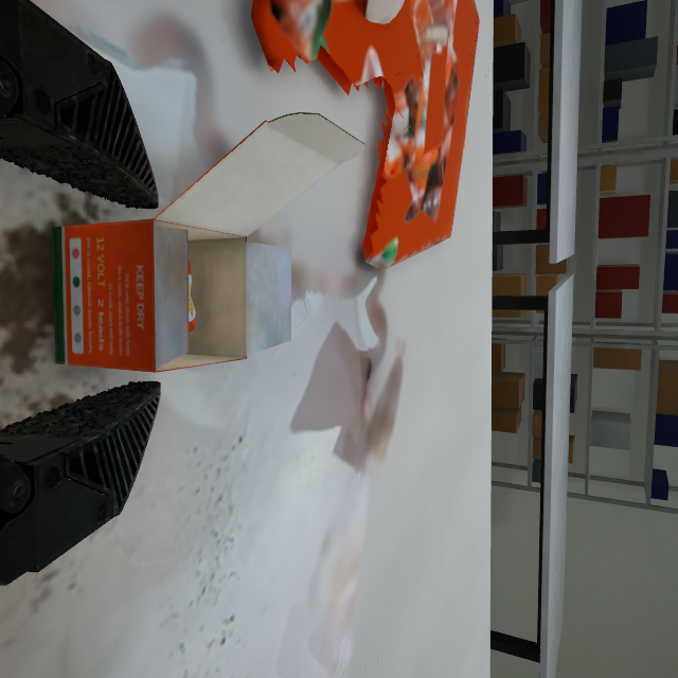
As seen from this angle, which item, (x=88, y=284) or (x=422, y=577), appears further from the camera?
(x=422, y=577)

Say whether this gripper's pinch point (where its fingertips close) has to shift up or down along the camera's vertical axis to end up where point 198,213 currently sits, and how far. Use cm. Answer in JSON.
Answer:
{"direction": "up", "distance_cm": 2.5}

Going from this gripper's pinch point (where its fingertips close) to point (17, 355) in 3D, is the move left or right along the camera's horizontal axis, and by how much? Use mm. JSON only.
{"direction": "left", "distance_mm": 38}

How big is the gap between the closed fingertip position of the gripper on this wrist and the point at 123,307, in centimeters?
2.6

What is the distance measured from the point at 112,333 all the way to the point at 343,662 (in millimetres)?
361

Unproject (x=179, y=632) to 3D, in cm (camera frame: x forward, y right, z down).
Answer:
(25.3, -7.5, 13.8)

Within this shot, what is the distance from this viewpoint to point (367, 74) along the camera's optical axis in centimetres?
38.1

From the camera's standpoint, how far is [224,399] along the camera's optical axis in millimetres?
276

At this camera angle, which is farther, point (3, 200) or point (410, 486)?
point (410, 486)

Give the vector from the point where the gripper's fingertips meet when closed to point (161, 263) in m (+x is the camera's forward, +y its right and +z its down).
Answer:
(-0.035, 0.014, -0.007)

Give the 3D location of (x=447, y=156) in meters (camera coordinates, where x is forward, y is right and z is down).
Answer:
(0.570, 0.115, -0.193)

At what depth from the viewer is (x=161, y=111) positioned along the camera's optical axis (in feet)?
0.76

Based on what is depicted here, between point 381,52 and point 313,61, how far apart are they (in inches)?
3.34

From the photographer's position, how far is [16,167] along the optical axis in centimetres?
17.6

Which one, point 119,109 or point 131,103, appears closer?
point 119,109

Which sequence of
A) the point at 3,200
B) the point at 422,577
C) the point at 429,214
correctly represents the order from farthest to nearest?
the point at 422,577
the point at 429,214
the point at 3,200

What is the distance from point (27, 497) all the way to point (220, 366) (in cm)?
16.1

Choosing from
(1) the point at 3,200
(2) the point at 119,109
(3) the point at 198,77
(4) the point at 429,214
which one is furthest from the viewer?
(4) the point at 429,214

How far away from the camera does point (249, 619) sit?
30.4 cm

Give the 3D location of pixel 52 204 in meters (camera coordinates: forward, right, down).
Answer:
(0.188, -0.100, -0.047)

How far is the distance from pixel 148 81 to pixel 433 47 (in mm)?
376

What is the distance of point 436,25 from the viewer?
1.712ft

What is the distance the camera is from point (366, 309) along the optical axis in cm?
43.3

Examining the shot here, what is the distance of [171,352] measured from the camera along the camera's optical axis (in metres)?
0.16

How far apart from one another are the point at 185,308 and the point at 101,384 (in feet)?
0.25

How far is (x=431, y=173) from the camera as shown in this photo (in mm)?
544

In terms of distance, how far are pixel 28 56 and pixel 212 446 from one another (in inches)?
7.64
